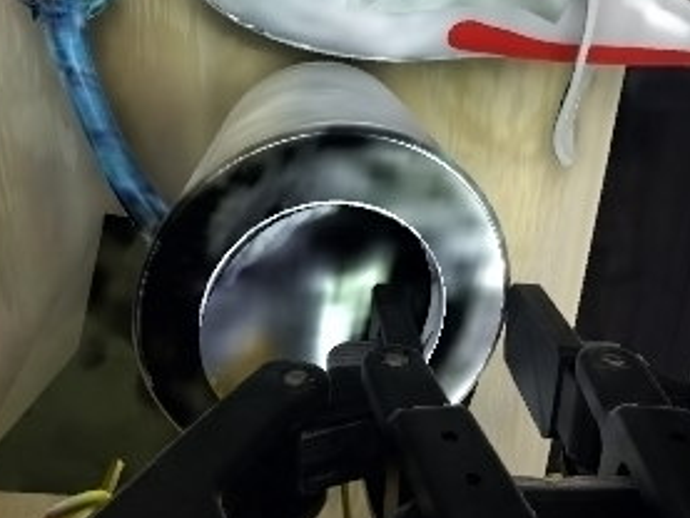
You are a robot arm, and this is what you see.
Tell me how far it is between the curved blue strip @ (51, 3) and the point at (312, 432). Report lengths in centimeters. Tell me briefly.
Answer:
Approximately 22.3 cm.
Depth estimate for the curved blue strip @ (51, 3), please. Report lengths in centimeters. Tell me briefly.
Answer:
Maybe 26.3 cm.
Which of the point at (66, 220) and the point at (354, 447) is at the greater distance from the camera? Answer in a sentence.
Answer:
My answer is the point at (66, 220).
Which has the larger depth value, the point at (312, 432) or the point at (556, 145)? Answer in a sentence.
Answer:
It would be the point at (556, 145).
Which is closest to the camera between the point at (287, 65) and the point at (636, 240)? Answer in a sentence.
Answer:
The point at (287, 65) is closest.
If I'm looking through this camera, how far away is the point at (287, 332), in centimeters? Tell me briefly.
Answer:
Somewhere near 16.8 cm.
Find the real distance, not the image one, between the point at (556, 145) and the point at (636, 240). Report lengths in centimeters. Tell me briefly.
Answer:
Best guess: 109.1 cm.
